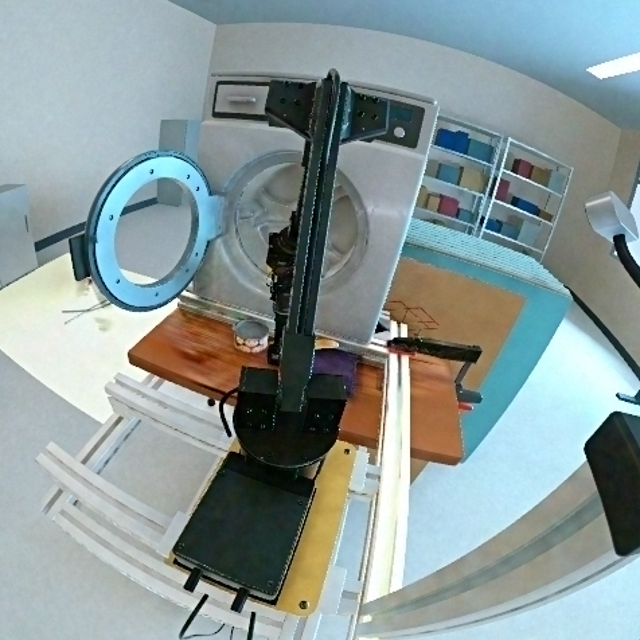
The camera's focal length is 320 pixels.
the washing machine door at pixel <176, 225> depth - 45.1 cm
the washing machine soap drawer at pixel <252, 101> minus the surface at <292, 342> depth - 17.9 cm
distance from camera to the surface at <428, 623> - 11.5 cm
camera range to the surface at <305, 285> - 23.7 cm
